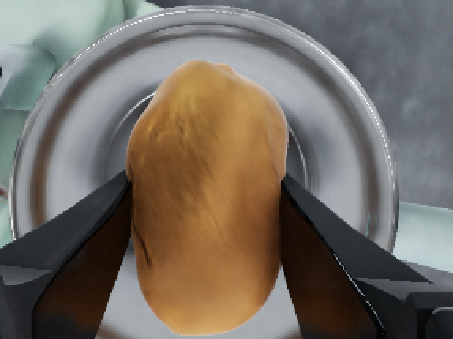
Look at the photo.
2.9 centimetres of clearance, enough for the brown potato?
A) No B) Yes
A)

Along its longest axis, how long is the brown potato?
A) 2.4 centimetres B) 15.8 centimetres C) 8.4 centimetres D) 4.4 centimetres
C)

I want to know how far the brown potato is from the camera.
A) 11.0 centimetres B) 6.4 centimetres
A)

